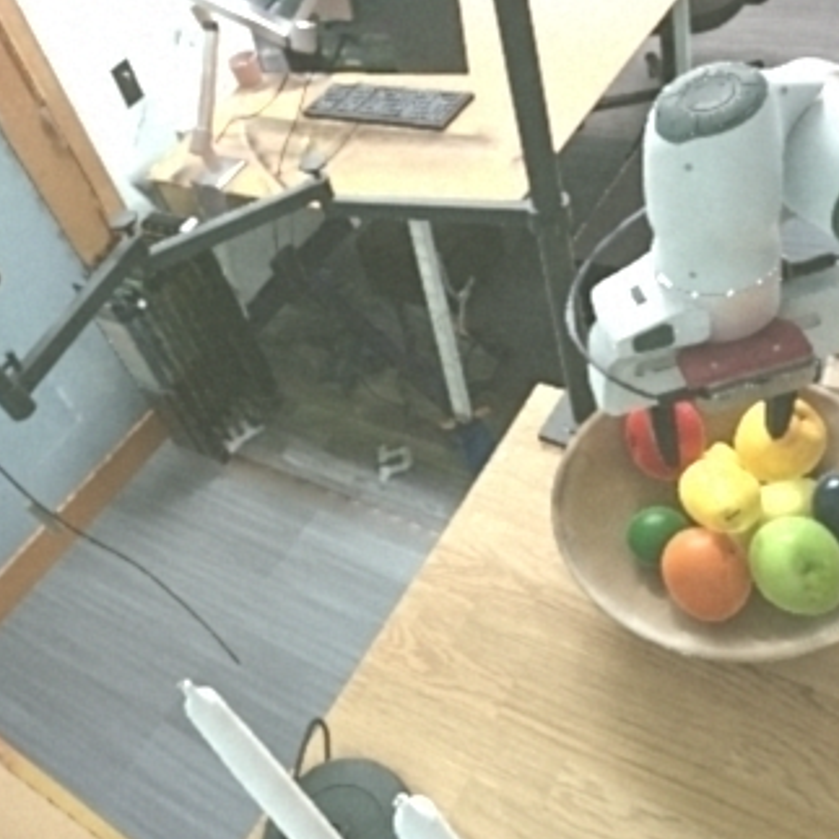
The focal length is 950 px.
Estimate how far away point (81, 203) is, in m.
2.104
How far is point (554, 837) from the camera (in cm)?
79.4
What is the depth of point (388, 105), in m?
2.075
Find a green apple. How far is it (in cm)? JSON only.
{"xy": [796, 564], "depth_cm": 79.5}
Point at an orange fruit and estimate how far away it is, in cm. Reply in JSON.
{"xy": [702, 564], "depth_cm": 82.6}
